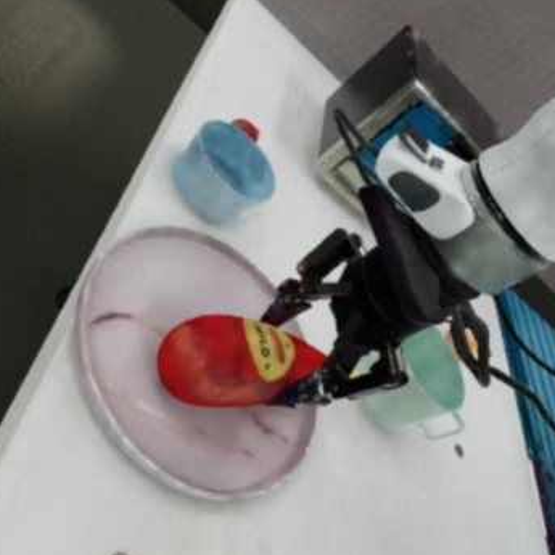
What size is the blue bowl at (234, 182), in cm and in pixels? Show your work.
Physical size ≈ 9.9 cm
Edge pixels: (191, 141), (255, 205)
Apparent size = √((255 − 191)² + (205 − 141)²) = 91 px
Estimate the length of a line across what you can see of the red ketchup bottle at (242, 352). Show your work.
Physical size ≈ 7.7 cm
Edge pixels: (242, 318), (242, 407)
Apparent size = 407 − 318 = 89 px
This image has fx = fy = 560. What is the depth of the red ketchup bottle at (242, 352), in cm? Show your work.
Distance from the camera = focal length × physical size / apparent size = 560 × 7.7 / 89 = 48.4 cm
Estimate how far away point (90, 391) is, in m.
0.422
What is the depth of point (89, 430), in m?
0.419
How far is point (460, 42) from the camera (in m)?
1.083
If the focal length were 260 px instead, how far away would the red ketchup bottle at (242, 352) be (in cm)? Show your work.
Distance from the camera = focal length × physical size / apparent size = 260 × 7.7 / 89 = 22.5 cm
